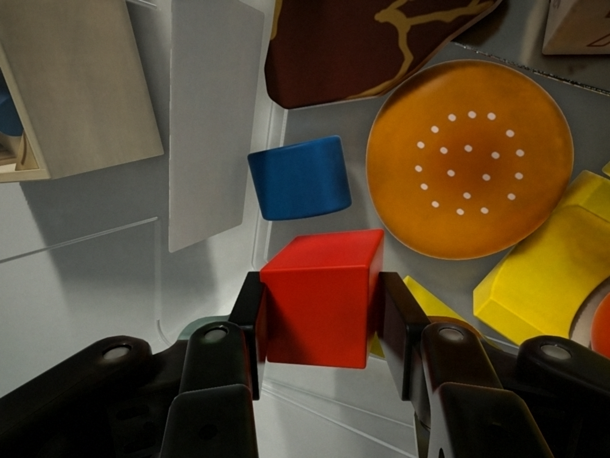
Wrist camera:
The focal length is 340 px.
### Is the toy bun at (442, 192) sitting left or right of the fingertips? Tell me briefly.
right

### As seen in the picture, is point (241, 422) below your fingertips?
Yes.

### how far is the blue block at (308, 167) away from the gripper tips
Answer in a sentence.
It's 4.9 centimetres.

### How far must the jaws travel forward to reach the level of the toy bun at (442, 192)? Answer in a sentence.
The toy bun at (442, 192) is 1.1 centimetres ahead.

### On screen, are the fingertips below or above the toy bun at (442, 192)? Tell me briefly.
In the picture, the fingertips are below the toy bun at (442, 192).

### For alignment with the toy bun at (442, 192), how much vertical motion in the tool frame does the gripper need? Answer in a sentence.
Move 3.6 centimetres up.

